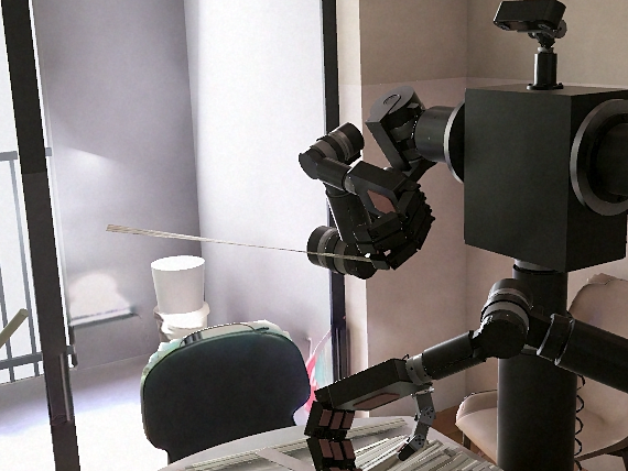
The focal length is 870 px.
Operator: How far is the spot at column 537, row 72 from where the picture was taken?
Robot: 174 centimetres
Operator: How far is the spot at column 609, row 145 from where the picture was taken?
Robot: 157 centimetres
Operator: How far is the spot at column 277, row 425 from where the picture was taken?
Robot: 246 centimetres
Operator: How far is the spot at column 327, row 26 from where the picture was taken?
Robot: 312 centimetres
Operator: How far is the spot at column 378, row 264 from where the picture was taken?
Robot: 159 centimetres
